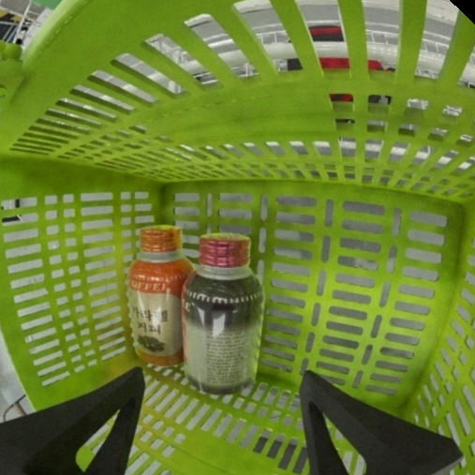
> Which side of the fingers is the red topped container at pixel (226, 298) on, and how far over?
1 millimeter right, approximately.
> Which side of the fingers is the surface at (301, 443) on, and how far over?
63 millimeters right, approximately.
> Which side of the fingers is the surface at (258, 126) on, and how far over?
13 millimeters right, approximately.
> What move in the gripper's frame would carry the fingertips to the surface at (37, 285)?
You'd move 148 millimeters left, 21 millimeters up and 57 millimeters forward.
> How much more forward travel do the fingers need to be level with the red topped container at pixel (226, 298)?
I'd say 64 millimeters.
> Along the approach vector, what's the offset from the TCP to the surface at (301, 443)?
It's 19 millimeters.
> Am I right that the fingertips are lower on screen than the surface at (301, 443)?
No.
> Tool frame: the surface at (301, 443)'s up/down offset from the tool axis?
Approximately 95 millimeters down.
